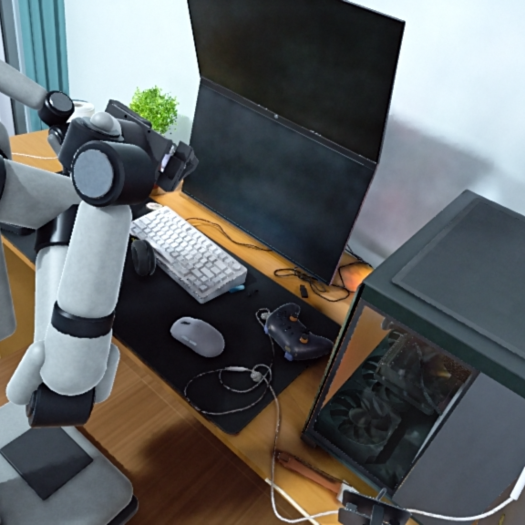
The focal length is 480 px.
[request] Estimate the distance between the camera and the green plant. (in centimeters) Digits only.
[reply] 146.6
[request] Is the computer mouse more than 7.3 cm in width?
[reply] no
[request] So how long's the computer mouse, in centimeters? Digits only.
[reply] 11.6
